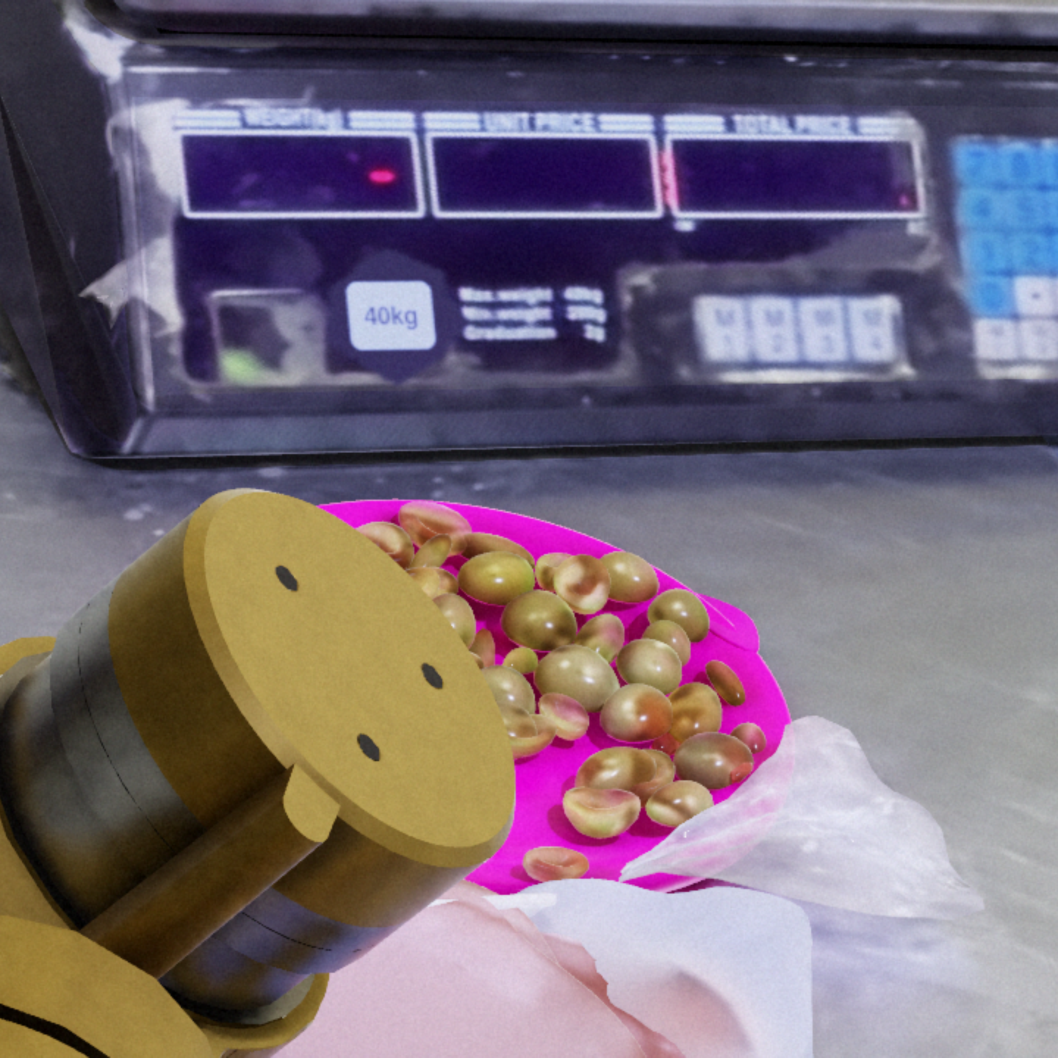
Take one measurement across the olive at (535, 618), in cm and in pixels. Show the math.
True size ≈ 2.1 cm
Endpoints: (504, 608), (576, 632)
Size in pixels = √((576 − 504)² + (632 − 608)²) = 76 px
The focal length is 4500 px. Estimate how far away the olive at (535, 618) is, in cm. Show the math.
Depth = focal length × true size / size in pixels = 4500 × 2.1 / 76 = 124.3 cm
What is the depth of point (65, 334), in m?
1.296
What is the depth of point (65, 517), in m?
1.246
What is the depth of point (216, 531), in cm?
60.9
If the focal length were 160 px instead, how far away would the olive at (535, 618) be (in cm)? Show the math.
Depth = focal length × true size / size in pixels = 160 × 2.1 / 76 = 4.4 cm
